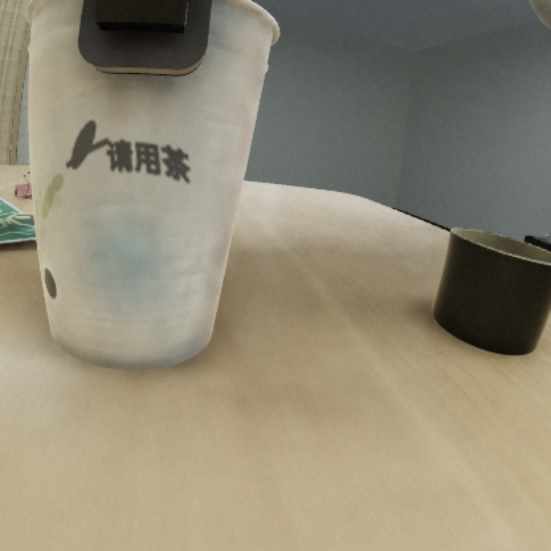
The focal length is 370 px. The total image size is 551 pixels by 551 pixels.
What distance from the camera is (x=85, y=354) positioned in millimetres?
88

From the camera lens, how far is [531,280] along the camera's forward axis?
0.381 ft

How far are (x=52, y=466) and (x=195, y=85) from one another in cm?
8.2

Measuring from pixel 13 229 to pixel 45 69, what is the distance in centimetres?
15.2

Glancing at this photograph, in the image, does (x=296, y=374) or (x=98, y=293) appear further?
(x=296, y=374)

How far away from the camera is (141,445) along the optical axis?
6.8 cm

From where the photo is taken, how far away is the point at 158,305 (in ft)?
0.282

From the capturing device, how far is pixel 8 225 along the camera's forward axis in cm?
17.9

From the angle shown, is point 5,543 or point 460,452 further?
point 460,452

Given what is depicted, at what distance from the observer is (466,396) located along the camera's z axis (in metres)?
0.101

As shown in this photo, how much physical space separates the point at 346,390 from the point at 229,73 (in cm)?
8.6

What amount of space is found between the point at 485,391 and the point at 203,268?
0.316 ft

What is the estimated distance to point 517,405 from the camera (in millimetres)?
96

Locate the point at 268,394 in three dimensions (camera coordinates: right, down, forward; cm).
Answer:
(-0.1, 3.1, 9.3)

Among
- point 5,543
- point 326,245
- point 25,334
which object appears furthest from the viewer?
point 326,245

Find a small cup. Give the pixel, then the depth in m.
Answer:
[488, 280], 0.125 m

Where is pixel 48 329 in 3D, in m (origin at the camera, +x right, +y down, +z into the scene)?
(-0.070, 0.018, 0.099)

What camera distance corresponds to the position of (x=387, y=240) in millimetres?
304
